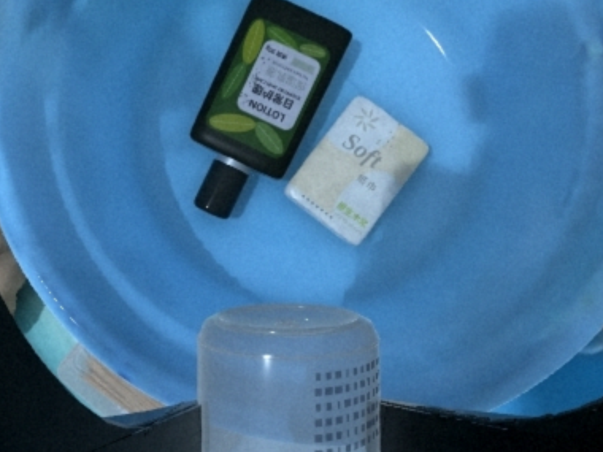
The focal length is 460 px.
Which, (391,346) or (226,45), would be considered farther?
(226,45)

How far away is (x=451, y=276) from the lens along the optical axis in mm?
226

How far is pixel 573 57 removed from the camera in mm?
200

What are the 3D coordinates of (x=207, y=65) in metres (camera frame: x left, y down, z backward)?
(0.054, -0.091, -0.257)

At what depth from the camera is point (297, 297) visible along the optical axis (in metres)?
0.249

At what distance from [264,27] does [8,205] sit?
14.8 centimetres

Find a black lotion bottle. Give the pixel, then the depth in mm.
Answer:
(254,97), 232 mm

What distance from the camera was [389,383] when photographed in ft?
0.592

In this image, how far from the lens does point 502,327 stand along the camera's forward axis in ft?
0.609

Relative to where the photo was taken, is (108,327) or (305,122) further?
(305,122)

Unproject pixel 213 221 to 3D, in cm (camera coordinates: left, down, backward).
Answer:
(4.9, -0.3, -25.4)

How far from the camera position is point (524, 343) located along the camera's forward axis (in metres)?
0.174

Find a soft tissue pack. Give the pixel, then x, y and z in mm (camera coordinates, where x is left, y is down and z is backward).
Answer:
[356,156], at (-28, -36, -241)

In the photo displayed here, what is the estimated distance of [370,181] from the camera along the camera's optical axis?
24.2 centimetres

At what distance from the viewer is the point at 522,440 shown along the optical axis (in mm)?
55

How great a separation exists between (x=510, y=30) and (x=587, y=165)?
77mm

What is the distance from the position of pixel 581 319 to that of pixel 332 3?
7.80 inches

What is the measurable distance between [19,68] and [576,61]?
223mm

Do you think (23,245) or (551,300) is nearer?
(23,245)
